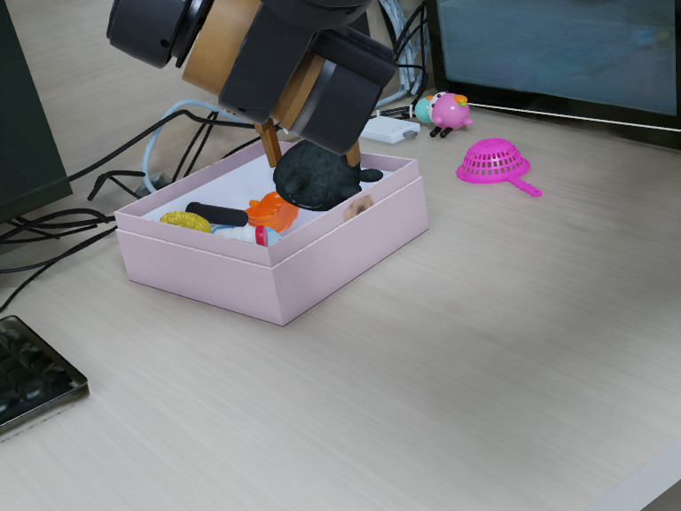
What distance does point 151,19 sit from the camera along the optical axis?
1.681ft

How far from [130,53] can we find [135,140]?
1.658 ft

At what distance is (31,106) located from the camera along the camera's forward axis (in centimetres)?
86.6

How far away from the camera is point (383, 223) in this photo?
88.0cm

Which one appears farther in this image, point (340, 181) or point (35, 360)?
point (340, 181)

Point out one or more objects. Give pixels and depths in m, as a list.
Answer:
- small white box [395, 129]: 1.174 m
- pink toy strainer [497, 147]: 1.016 m

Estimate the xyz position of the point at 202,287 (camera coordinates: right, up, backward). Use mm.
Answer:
(-117, -28, -858)

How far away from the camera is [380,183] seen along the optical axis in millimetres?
871

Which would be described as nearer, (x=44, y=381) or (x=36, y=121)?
(x=44, y=381)

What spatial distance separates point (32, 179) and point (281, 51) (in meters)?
0.44

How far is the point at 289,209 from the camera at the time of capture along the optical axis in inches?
37.83

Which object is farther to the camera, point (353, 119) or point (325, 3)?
point (353, 119)

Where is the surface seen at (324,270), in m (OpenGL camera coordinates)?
(-0.013, -0.012, -0.832)

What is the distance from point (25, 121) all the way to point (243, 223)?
208mm

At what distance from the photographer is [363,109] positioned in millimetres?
530

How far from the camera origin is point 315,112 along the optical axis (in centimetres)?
53.2

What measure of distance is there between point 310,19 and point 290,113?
9.6cm

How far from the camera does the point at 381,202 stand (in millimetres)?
873
